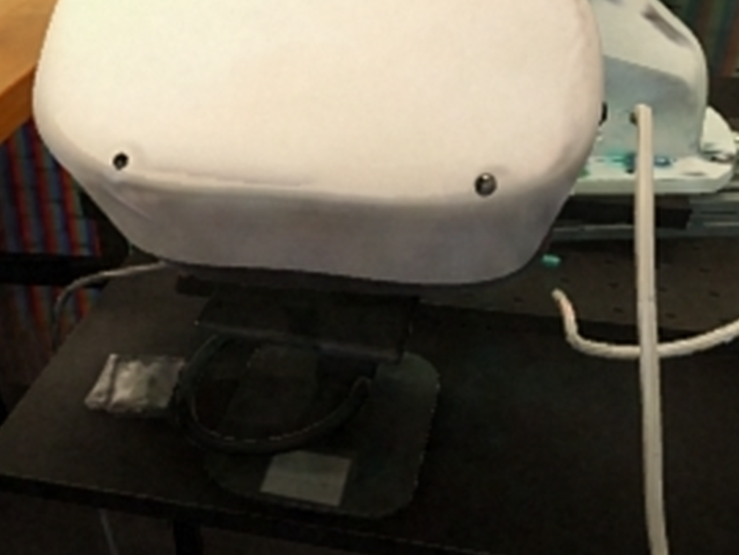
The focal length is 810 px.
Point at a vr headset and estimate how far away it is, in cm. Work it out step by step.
Location: (281, 141)
Endpoints: (33, 90), (601, 115)
Span in pixels = sqrt((601 - 33)^2 + (115 - 90)^2) = 569 px
Real span: about 15.6 cm
Depth = focal length * real span / span in pixels = 810 * 15.6 / 569 = 22.2 cm
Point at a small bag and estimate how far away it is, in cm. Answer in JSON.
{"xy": [157, 383], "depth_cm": 39.5}
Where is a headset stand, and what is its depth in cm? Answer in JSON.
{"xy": [328, 342], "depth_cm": 27.4}
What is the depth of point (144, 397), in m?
0.388
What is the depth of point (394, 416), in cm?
37.4
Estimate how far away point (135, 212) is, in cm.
24.2
